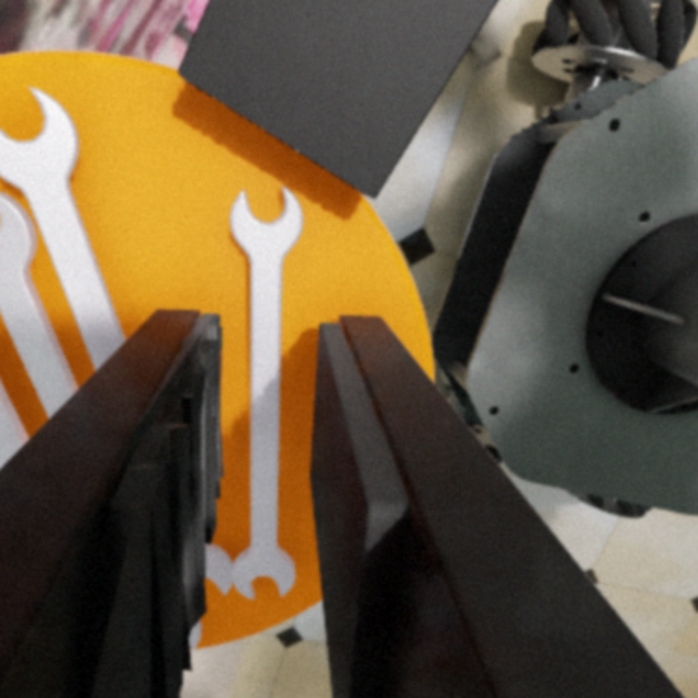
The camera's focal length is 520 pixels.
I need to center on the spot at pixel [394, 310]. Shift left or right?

right

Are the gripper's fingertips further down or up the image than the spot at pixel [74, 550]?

up

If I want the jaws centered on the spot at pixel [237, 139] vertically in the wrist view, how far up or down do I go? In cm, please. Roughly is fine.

4 cm up

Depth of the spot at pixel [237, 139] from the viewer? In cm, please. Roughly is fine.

7 cm

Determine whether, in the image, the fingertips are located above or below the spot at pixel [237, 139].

below

